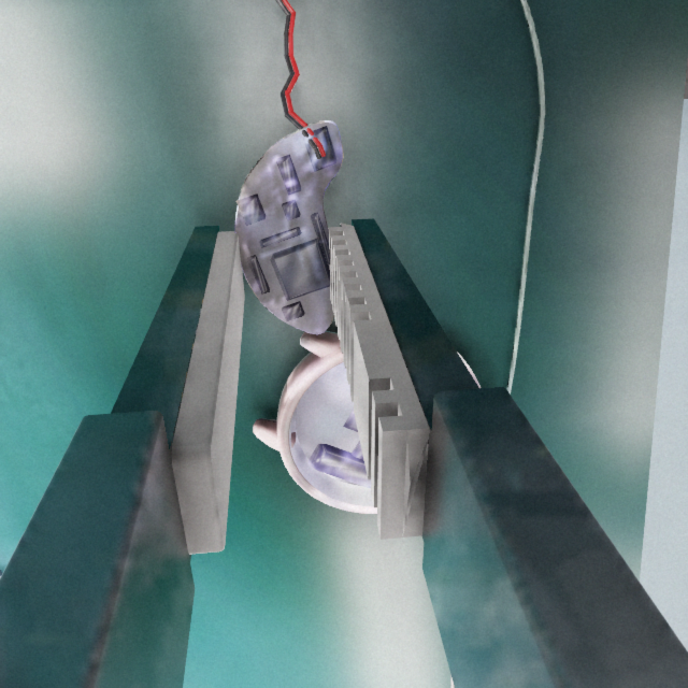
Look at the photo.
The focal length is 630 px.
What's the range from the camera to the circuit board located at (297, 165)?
About 91 millimetres
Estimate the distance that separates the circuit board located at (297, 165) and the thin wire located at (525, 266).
About 53 millimetres
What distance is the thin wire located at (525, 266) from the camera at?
About 121 millimetres
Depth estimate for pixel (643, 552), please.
About 1280 millimetres
